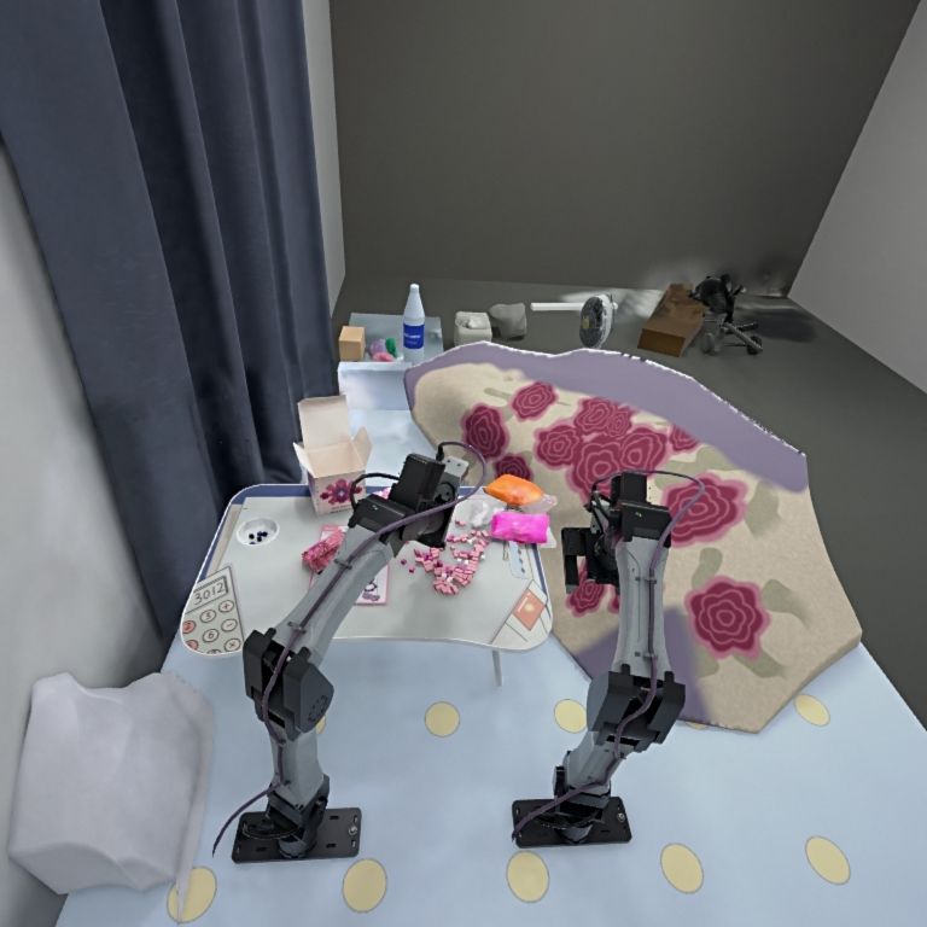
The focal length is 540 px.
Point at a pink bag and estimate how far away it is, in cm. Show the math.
Position in the image: (509, 524)
Edges: (491, 527), (550, 531)
Apparent span = √((550 − 491)² + (531 − 527)²) = 59 px
Actual span ≈ 12.1 cm
Depth = focal length × actual span ÷ apparent span = 540 × 12.1 ÷ 59 = 110.7 cm
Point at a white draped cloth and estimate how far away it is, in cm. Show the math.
Position in the image: (141, 776)
Edges: (18, 771), (205, 803)
Apparent span = √((205 − 18)² + (803 − 771)²) = 190 px
Actual span ≈ 30.0 cm
Depth = focal length × actual span ÷ apparent span = 540 × 30.0 ÷ 190 = 85.3 cm
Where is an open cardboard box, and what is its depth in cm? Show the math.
Position in the image: (333, 491)
Edges: (300, 463), (370, 440)
Apparent span = √((370 − 300)² + (463 − 440)²) = 74 px
Actual span ≈ 15.2 cm
Depth = focal length × actual span ÷ apparent span = 540 × 15.2 ÷ 74 = 110.9 cm
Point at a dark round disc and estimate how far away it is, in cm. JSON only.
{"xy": [589, 322], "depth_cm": 249.5}
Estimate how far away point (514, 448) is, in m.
1.478
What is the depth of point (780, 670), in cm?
114.3
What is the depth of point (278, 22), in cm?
123.5
